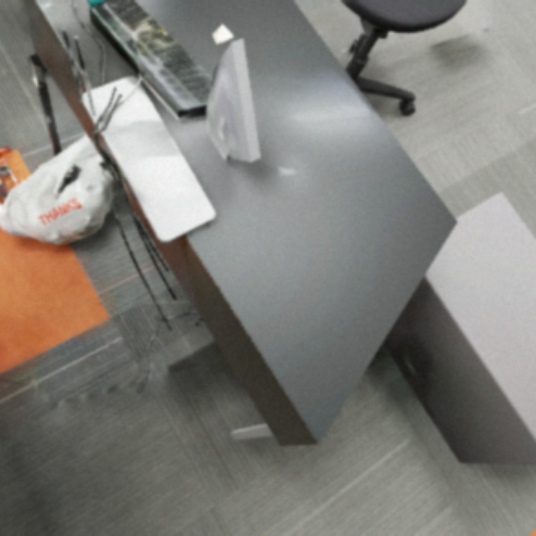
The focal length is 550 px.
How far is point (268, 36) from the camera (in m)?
1.113
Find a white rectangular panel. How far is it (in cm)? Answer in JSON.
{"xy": [145, 170], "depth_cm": 94.2}
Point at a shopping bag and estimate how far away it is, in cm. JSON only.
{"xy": [57, 201], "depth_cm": 145.9}
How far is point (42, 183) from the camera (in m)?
1.471
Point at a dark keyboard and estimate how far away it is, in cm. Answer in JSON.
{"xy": [155, 45], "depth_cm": 100.1}
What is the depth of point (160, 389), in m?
1.569
